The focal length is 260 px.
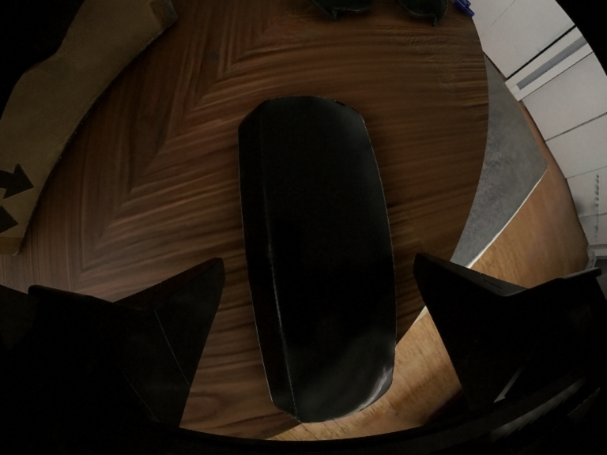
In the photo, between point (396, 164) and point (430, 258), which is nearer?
point (430, 258)

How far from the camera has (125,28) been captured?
10.3 centimetres

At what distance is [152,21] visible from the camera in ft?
0.39

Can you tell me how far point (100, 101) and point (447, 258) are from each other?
257 millimetres

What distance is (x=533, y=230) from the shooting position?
1.22 metres

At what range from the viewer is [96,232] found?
12.3 cm

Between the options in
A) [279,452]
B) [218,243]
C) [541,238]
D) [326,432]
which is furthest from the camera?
[541,238]

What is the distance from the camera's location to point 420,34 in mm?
149

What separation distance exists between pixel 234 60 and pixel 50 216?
0.560ft

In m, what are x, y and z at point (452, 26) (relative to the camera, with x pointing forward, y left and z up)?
(0.153, -0.135, 0.182)

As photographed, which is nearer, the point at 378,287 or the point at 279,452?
the point at 279,452

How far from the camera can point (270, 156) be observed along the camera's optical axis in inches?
3.96

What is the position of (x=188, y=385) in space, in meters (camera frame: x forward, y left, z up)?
(0.071, 0.040, -0.055)

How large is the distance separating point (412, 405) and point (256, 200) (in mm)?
1492

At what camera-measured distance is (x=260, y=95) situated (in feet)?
0.44

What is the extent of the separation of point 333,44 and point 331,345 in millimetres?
178

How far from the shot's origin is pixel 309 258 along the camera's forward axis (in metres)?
0.10
